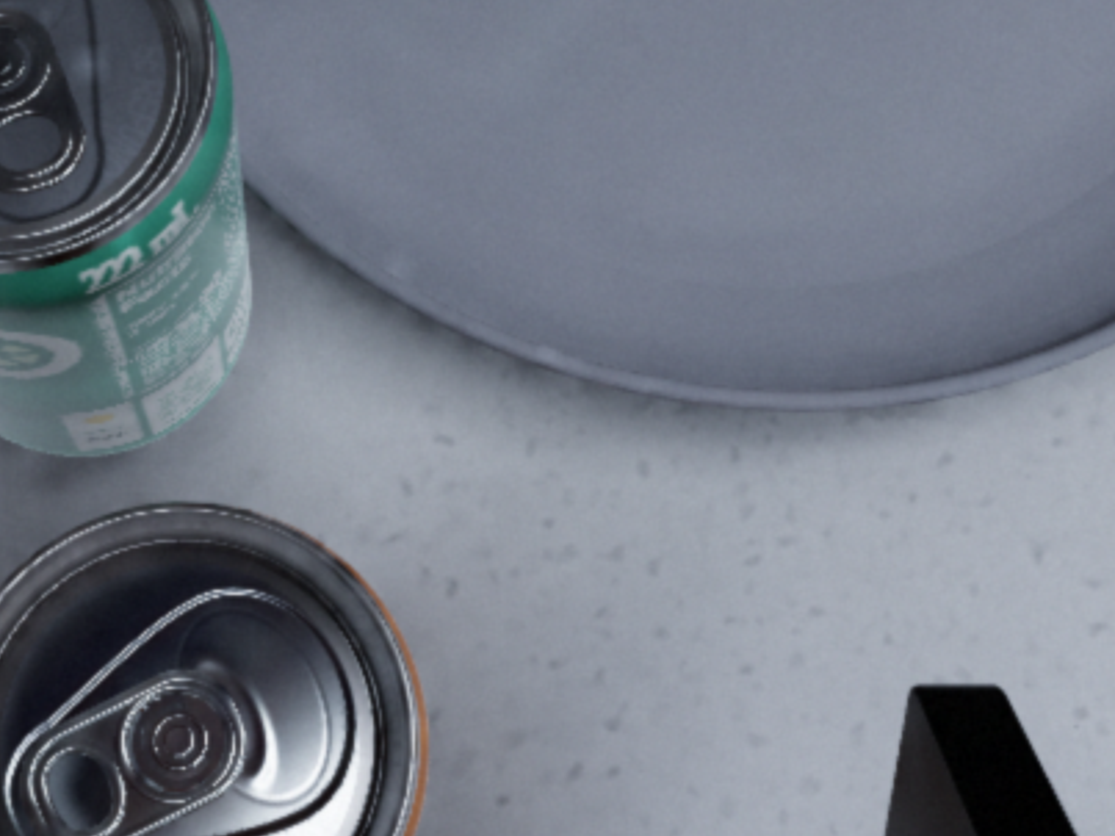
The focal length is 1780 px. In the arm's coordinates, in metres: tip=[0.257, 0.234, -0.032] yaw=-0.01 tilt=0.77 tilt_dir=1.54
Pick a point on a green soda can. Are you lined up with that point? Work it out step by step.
Green soda can: pixel (98, 167)
Where the gripper would land, going straight down: (364, 718)
Gap right in the picture ~ -0.033 m
Gap up in the picture ~ 0.067 m
Picture right, in the arm's axes = (cos(yaw), sin(yaw)) = (cos(-0.01), sin(-0.01)) = (1.000, -0.010)
Picture up, in the arm's axes = (-sin(yaw), cos(yaw)) = (0.010, 1.000)
Move = gap right * picture right + gap up * picture up = -0.033 * (1.000, -0.010) + 0.067 * (0.010, 1.000) = (-0.032, 0.067) m
Target = tip + move = (0.257, 0.234) + (-0.032, 0.067) = (0.225, 0.301) m
Length of the move = sqrt((-0.032)**2 + 0.067**2) = 0.074 m
Lined up (within 0.02 m)? 0.074 >= 0.02, so no
